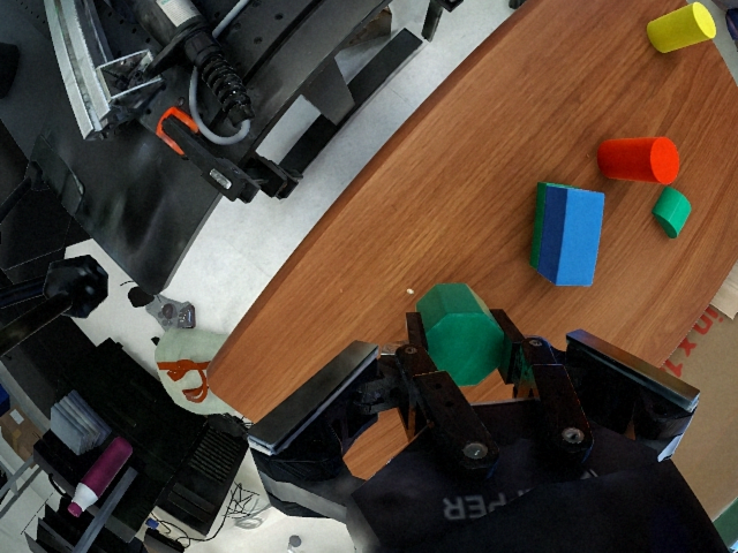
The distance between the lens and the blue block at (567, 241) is 178 mm.
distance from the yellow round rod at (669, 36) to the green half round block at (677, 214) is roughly 148 mm
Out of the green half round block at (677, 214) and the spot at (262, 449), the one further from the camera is the green half round block at (677, 214).
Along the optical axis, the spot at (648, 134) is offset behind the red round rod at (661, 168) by 47 mm.
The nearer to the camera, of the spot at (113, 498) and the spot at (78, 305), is the spot at (78, 305).
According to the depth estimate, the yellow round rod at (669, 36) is 142 mm from the camera.
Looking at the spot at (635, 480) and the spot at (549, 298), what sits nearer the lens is the spot at (635, 480).
